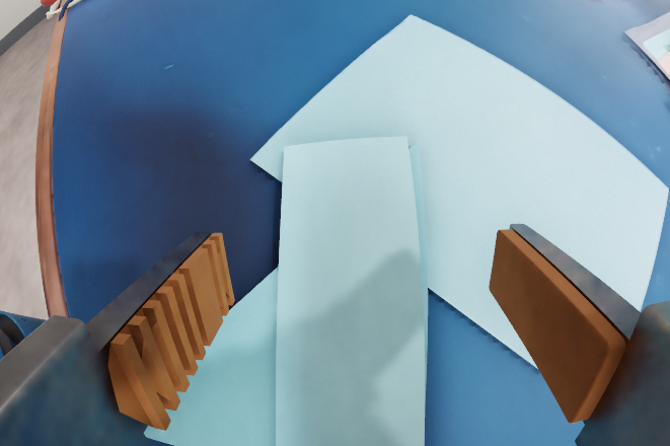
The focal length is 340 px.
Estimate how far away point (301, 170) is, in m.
0.107
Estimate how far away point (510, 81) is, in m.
0.121
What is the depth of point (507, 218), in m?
0.102
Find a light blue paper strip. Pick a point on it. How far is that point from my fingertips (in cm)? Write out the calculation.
Where the fingertips would meet: at (361, 264), depth ≈ 6.8 cm
Light blue paper strip: at (333, 226), depth ≈ 9.7 cm
Forward = object depth − fingertip depth = 9.7 − 6.8 = 2.9 cm
Right of the fingertips ≈ -0.5 cm
Down from the fingertips ≈ -0.8 cm
Straight-line distance = √(forward² + right² + down²) = √(2.9² + (-0.5)² + (-0.8)²) = 3.0 cm
